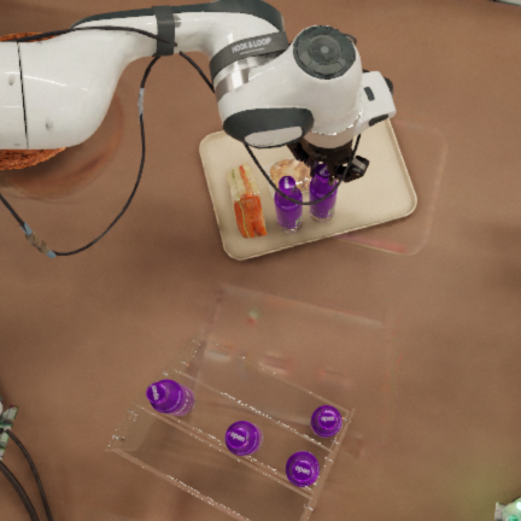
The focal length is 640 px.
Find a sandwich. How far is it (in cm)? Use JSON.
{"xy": [251, 197], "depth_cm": 112.6}
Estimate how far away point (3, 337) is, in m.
1.17
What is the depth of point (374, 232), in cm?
122.5
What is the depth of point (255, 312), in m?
1.18
